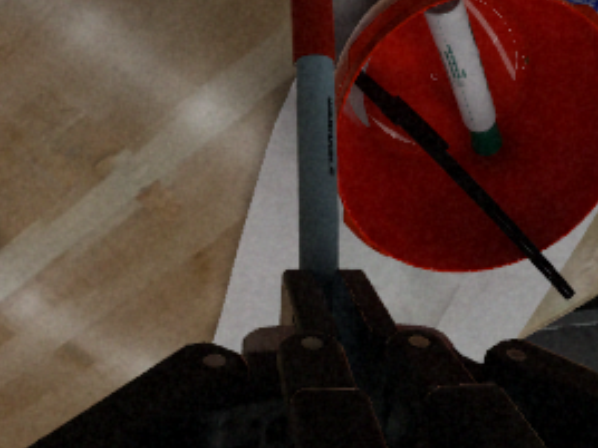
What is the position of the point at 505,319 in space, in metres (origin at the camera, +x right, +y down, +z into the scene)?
(0.143, 0.063, 0.455)

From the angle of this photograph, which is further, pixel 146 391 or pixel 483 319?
pixel 483 319

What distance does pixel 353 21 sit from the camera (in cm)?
31.8

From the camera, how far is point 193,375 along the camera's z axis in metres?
0.110

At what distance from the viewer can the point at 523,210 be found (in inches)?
13.33

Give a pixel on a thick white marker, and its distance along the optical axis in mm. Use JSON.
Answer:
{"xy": [469, 79], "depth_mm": 299}

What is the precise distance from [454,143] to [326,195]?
0.217 m

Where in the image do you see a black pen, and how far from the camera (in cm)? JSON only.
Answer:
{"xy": [418, 137], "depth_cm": 32.5}

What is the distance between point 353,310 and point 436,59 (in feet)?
0.747

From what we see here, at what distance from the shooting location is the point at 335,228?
6.81 inches

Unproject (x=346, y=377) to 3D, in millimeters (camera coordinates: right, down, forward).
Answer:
(8, 25, 112)

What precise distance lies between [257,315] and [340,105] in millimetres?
197

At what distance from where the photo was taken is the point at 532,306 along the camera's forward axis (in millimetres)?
450

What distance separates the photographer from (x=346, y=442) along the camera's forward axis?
88 millimetres

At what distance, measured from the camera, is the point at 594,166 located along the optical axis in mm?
310

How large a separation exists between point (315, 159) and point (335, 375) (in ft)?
0.245

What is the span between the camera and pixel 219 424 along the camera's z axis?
0.112 metres
